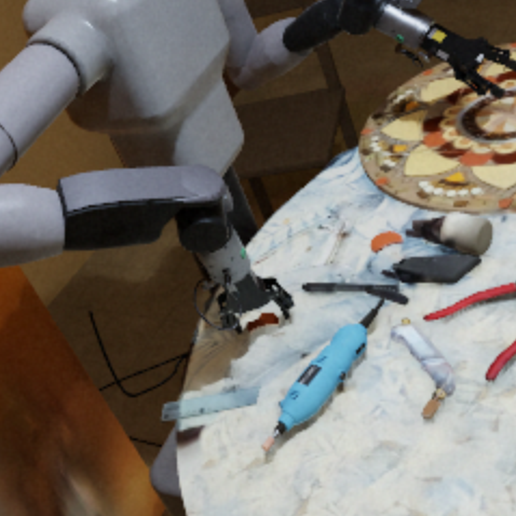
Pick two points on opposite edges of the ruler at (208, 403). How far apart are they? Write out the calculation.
True size ≈ 13.7 cm
Edge pixels: (162, 413), (258, 394)
Apparent size = √((258 - 162)² + (413 - 394)²) = 98 px
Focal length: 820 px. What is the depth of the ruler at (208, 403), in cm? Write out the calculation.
Depth = focal length × true size / apparent size = 820 × 13.7 / 98 = 114.6 cm
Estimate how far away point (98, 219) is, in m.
0.90
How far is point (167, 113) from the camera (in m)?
1.18
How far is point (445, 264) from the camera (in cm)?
114.0
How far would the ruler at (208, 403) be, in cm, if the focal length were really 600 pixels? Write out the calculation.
Depth = focal length × true size / apparent size = 600 × 13.7 / 98 = 83.9 cm
